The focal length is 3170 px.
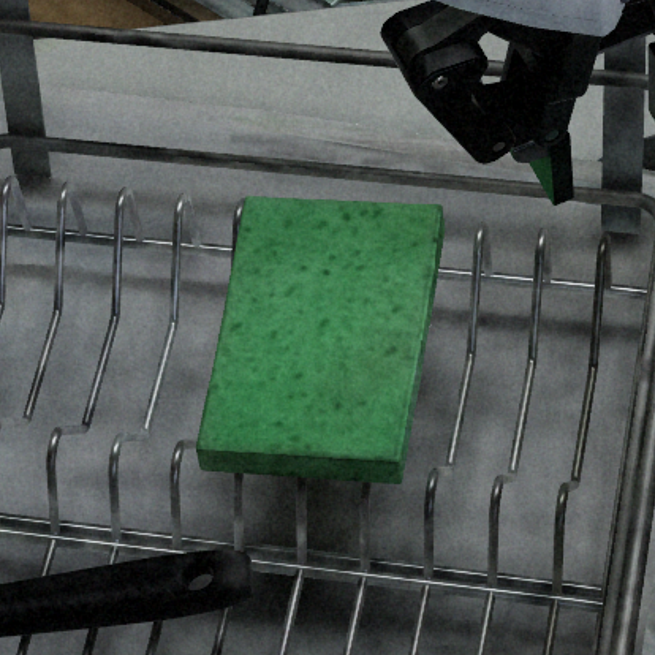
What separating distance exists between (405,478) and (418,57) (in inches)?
12.17

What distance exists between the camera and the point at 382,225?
1.198 meters

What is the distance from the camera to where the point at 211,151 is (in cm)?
132.3

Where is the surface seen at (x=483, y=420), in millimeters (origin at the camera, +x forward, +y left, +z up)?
(1233, -60, -36)

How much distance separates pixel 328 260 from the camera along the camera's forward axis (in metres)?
1.191

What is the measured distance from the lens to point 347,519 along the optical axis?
3.973 feet

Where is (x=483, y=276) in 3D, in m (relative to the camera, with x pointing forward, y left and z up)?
(1.247, -0.061, 0.020)

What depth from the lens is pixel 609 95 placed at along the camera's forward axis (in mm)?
1231

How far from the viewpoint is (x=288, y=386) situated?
3.797 ft

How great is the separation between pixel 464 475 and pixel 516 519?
28 mm

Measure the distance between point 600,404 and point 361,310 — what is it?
11.6 cm

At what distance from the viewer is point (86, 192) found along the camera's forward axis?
131.6 centimetres

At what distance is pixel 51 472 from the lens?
1168mm
